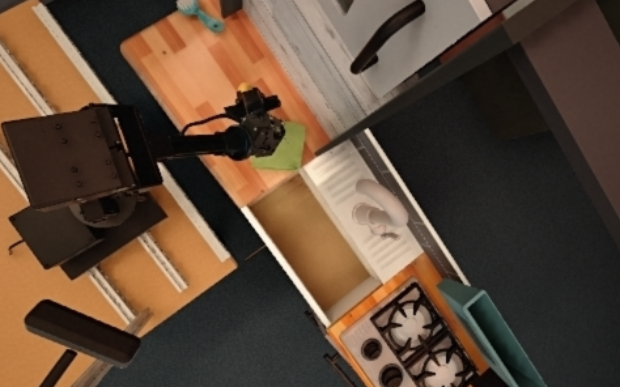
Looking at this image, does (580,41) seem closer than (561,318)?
Yes

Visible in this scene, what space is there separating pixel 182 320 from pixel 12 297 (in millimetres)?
648

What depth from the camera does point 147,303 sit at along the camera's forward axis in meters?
0.664

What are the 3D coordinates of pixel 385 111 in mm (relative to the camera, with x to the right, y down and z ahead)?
(80, -87, 344)

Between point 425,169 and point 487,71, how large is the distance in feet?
1.450

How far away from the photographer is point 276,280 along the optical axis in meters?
1.265

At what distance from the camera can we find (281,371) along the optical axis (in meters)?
1.267

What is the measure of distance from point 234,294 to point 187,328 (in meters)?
0.204

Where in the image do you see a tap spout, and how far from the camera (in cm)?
(395,211), 51.4 cm

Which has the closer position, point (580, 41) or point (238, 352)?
point (580, 41)

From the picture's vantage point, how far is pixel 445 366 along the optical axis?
76.0 centimetres

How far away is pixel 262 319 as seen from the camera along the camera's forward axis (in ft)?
4.116

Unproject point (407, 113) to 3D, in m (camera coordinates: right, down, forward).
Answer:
(0.411, -0.339, 1.362)

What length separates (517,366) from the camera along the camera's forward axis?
681 mm

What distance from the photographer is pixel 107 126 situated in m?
0.281

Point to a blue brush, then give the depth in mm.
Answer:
[185,8], 665 mm

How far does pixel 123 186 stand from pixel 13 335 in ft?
1.939

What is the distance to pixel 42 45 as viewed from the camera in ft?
2.081

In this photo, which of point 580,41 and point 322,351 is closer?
point 580,41
